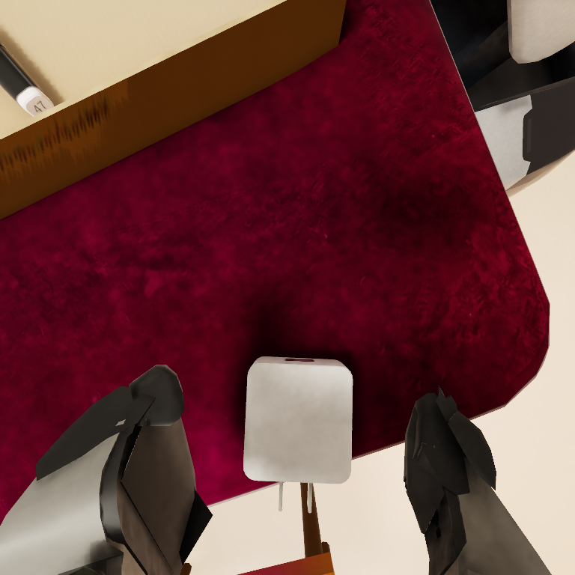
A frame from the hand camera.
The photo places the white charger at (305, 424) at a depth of 12.1 centimeters.
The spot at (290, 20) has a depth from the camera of 12.8 centimeters.
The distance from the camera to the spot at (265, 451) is 12.0 centimeters.
